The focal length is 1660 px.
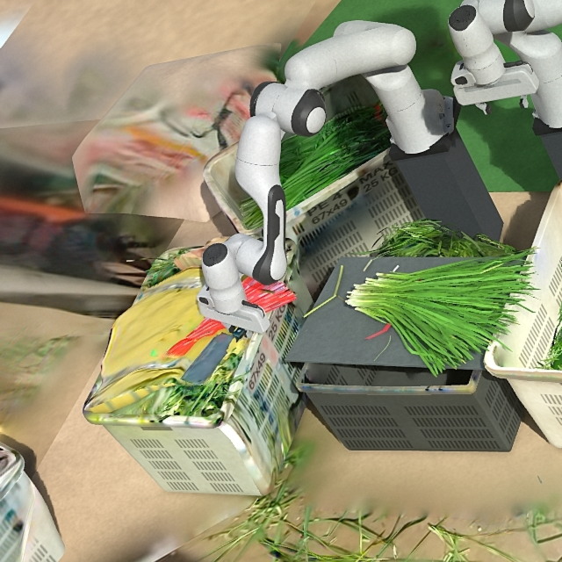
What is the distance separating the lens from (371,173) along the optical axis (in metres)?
4.75

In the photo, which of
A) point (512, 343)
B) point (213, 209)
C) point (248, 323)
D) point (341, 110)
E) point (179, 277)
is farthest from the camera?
point (213, 209)

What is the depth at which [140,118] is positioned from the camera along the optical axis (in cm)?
587.4

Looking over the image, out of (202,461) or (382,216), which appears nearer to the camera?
(202,461)

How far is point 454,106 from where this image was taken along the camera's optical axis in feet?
15.04

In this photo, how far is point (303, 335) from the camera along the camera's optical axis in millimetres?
4385

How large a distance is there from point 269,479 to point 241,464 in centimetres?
10.8

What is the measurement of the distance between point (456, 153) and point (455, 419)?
0.82m

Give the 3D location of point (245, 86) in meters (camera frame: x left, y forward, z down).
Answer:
(0.125, 5.832, -0.682)

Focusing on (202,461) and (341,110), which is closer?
(202,461)

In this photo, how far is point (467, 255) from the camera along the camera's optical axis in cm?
445.0

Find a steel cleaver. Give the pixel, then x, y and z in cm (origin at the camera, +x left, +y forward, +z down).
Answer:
(201,367), at (20.8, 435.9, 22.7)

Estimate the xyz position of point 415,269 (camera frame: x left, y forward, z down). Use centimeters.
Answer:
(-35.4, 437.0, -3.1)

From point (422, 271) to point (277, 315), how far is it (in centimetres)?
48.5

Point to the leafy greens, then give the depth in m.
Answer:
(176, 400), 4.324 m

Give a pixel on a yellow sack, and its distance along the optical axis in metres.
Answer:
(132,349), 4.501 metres

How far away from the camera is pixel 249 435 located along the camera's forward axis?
435.0 cm

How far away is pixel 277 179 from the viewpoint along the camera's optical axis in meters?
4.20

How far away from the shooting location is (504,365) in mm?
4000

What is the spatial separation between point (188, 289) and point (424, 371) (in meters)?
0.69
